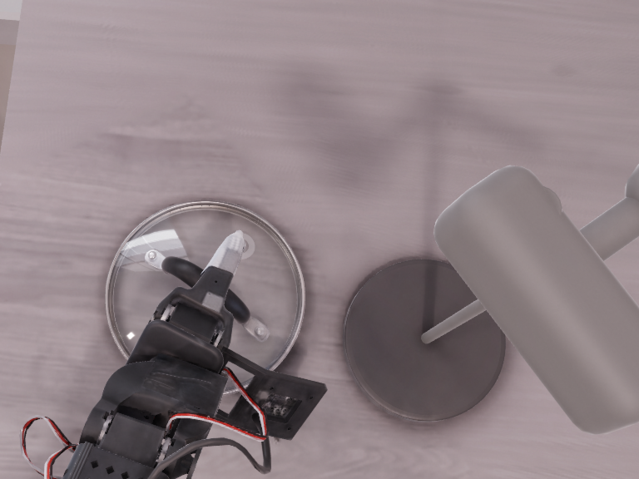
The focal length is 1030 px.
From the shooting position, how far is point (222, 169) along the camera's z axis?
78.0 cm

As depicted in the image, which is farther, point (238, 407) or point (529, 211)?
point (238, 407)

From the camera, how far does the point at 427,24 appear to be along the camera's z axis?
2.711ft

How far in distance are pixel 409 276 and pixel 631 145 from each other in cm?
21.5

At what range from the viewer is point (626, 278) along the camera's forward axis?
0.796m

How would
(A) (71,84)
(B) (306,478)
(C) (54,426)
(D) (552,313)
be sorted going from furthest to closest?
(A) (71,84) > (B) (306,478) > (C) (54,426) > (D) (552,313)

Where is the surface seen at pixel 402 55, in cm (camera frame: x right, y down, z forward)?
(6.5, -14.6, 81.8)

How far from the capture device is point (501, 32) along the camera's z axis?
2.729 ft

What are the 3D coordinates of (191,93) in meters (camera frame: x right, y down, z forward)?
(-0.098, -0.113, 0.791)

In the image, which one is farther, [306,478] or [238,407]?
[306,478]

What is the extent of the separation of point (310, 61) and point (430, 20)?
0.104 meters

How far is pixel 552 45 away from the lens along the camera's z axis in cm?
83.4

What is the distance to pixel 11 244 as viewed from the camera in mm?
748

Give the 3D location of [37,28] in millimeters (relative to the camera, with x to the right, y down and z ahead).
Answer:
(-218, -163, 789)

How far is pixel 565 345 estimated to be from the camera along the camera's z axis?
271mm

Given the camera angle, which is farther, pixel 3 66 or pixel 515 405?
pixel 3 66

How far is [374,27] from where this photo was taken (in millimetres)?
821

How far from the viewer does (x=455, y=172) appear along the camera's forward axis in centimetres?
80.0

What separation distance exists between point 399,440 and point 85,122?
33.3 cm

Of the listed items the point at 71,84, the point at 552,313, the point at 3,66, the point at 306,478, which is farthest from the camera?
the point at 3,66

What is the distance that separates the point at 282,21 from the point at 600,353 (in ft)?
1.934

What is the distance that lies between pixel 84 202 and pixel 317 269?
0.181m
